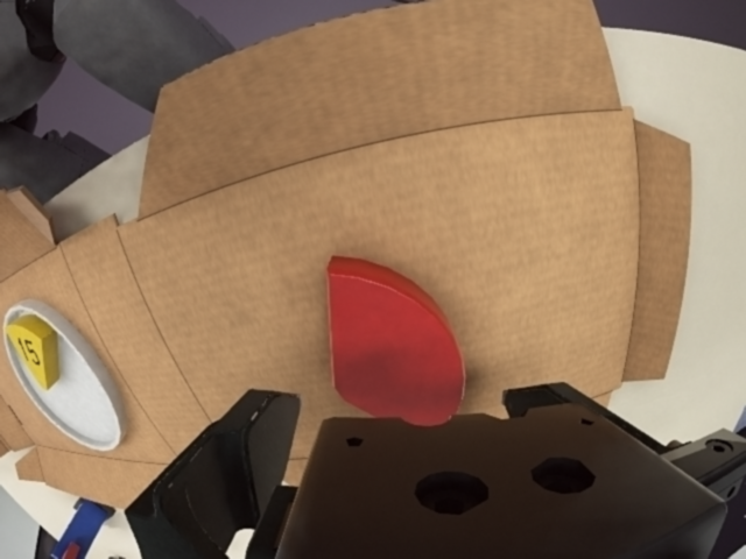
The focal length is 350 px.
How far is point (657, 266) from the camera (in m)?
0.12
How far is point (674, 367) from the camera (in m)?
0.15
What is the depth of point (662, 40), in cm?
8.7
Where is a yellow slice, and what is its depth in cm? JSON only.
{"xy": [39, 335], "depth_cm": 12.4}
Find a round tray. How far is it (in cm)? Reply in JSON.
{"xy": [91, 389], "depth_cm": 15.5}
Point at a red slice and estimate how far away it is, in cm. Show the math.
Pixel: (375, 358)
Edge pixels: (329, 343), (455, 336)
Span in pixels = √((455 - 329)² + (343 - 336)²) = 126 px
Real span ≈ 4.5 cm
Distance = focal length · real span / span in pixels = 350 · 4.5 / 126 = 12.5 cm
